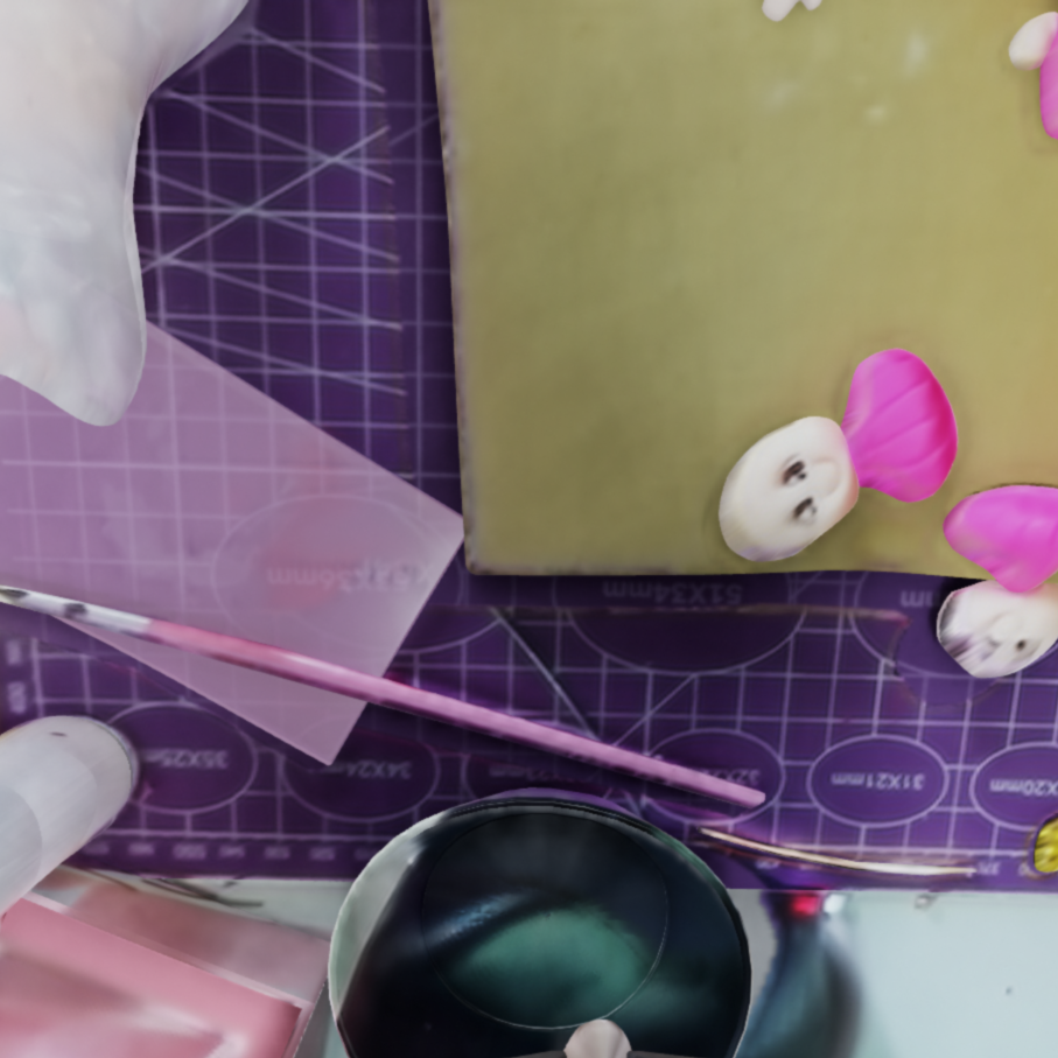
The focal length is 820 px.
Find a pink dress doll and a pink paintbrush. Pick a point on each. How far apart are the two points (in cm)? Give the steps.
Pink dress doll: at (766, 520), depth ≈ 15.8 cm
Pink paintbrush: at (253, 659), depth ≈ 16.9 cm
Gap in the image plane ≈ 10.6 cm
Depth gap = 16.9 − 15.8 = 1.1 cm
Distance = √(gap in the image plane² + depth gap²) = √(10.6² + 1.1²) = 10.7 cm
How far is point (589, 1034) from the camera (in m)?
0.128
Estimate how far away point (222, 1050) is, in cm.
19.5
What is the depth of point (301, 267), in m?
0.164
